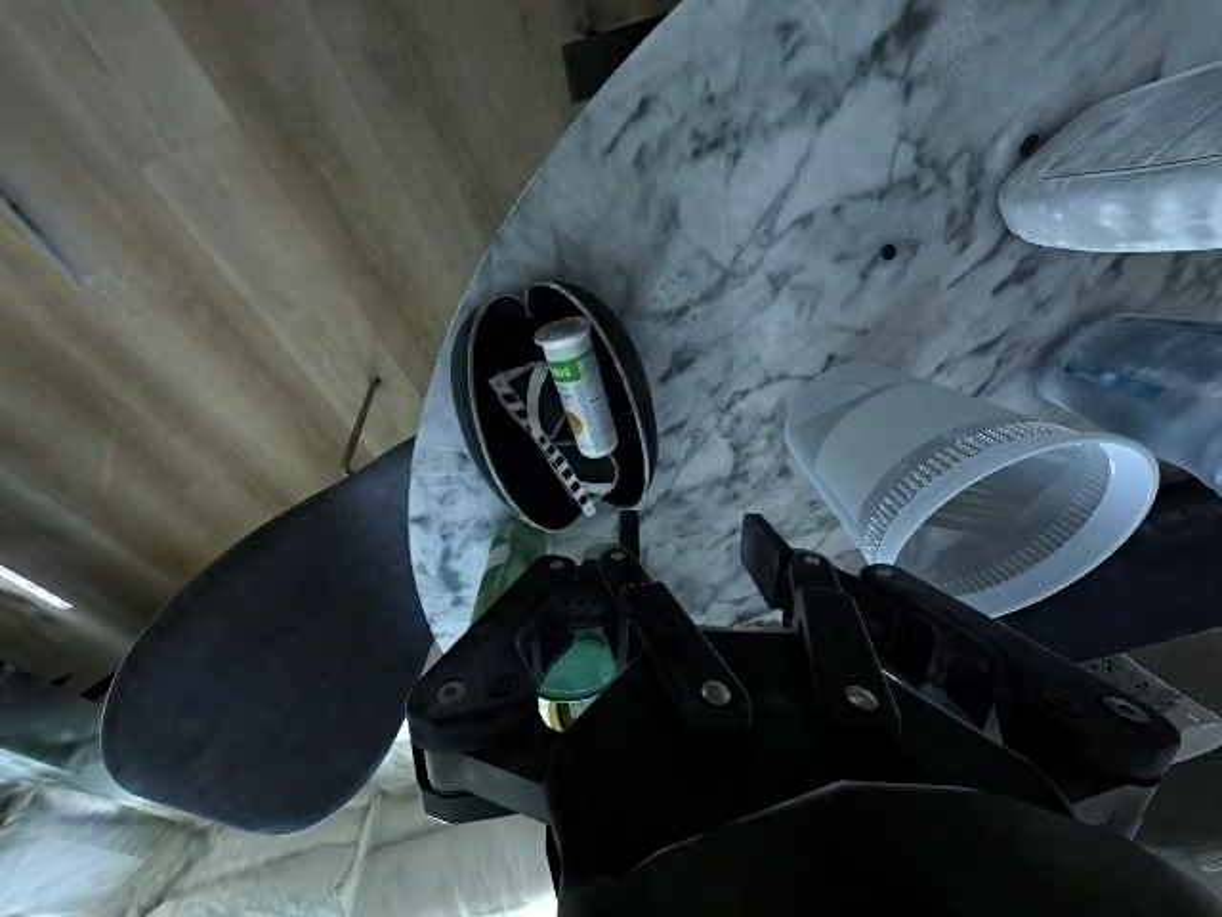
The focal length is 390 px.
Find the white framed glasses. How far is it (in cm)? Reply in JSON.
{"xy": [537, 375], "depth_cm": 23.6}
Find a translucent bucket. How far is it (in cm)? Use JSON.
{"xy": [984, 528], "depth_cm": 23.0}
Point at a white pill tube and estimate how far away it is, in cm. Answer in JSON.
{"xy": [571, 386], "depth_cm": 22.9}
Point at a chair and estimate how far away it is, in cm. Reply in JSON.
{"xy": [287, 730], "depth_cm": 54.4}
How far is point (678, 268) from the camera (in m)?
0.231
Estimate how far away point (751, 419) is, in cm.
29.0
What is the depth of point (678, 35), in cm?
17.9
